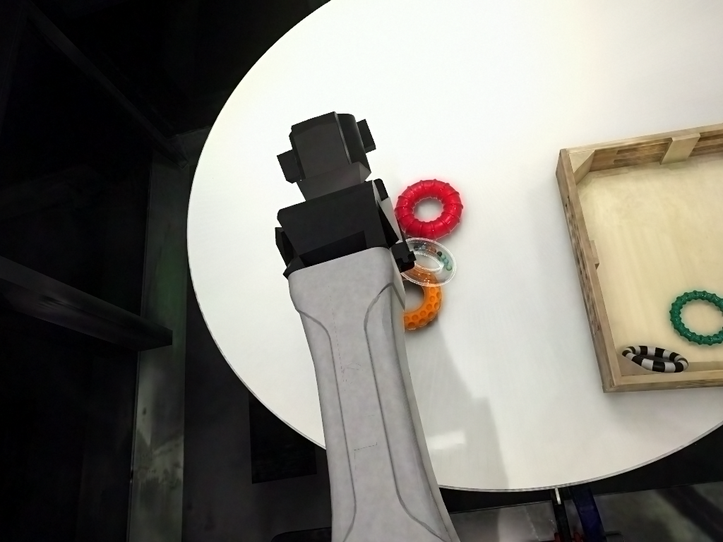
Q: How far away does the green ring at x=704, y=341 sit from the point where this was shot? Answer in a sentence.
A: It's roughly 20.6 inches from the lens.
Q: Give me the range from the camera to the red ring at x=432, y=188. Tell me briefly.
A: Somewhere near 26.3 inches.
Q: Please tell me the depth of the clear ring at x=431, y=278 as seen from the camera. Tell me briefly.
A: 23.3 inches.
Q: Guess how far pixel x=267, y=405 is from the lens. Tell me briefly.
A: About 24.9 inches from the camera.
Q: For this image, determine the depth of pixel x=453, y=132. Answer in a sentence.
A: Its depth is about 28.7 inches.
